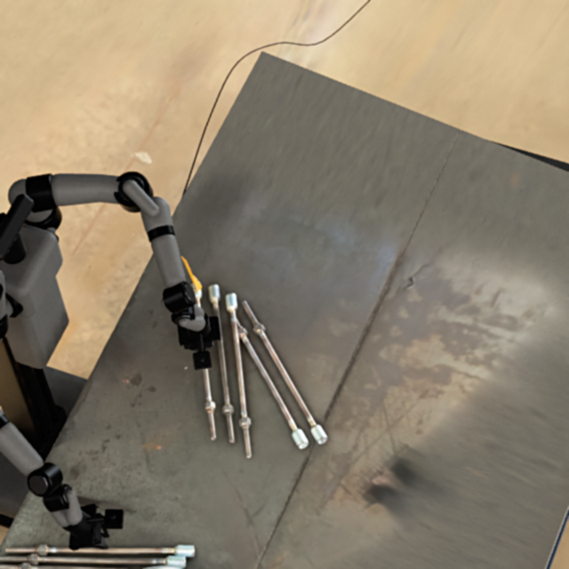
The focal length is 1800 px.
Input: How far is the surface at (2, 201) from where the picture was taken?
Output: Around 19ft
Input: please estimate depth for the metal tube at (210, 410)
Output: Around 14ft
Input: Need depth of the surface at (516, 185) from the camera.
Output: Around 15ft
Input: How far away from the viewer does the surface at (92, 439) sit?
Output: Around 14ft
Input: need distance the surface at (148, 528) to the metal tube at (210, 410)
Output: Around 1ft
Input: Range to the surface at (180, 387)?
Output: Around 15ft
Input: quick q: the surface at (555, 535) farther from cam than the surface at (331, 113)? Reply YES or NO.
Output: NO
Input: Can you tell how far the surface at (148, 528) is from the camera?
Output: Around 14ft
